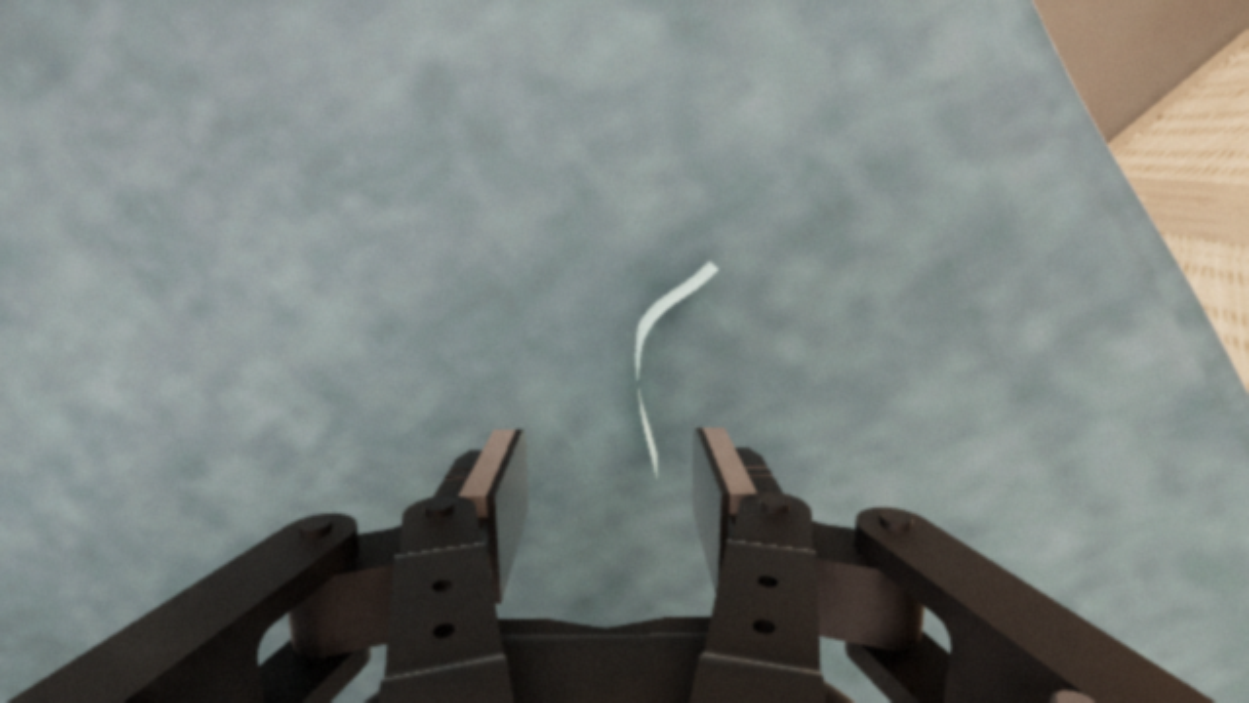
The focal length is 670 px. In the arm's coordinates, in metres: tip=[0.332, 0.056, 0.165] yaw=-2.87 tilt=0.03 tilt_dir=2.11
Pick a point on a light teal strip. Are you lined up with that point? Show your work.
Light teal strip: at (705, 274)
Going straight down, the gripper lands at: (609, 382)
Offset right in the image ≈ 0.029 m
Offset up in the image ≈ 0.038 m
Image right, in the arm's axes = (cos(yaw), sin(yaw)) = (cos(-2.87), sin(-2.87)) = (-0.963, -0.268)
Image up, in the arm's axes = (-sin(yaw), cos(yaw)) = (0.268, -0.963)
Move = offset right × image right + offset up × image up = 0.029 × (-0.963, -0.268) + 0.038 × (0.268, -0.963) = (-0.018, -0.044) m
Target = tip + move = (0.332, 0.056) + (-0.018, -0.044) = (0.314, 0.012) m
Distance to move = √((-0.018)² + (-0.044)²) = 0.048 m
Lined up (within 0.02 m)? 0.048 ≥ 0.02, so no
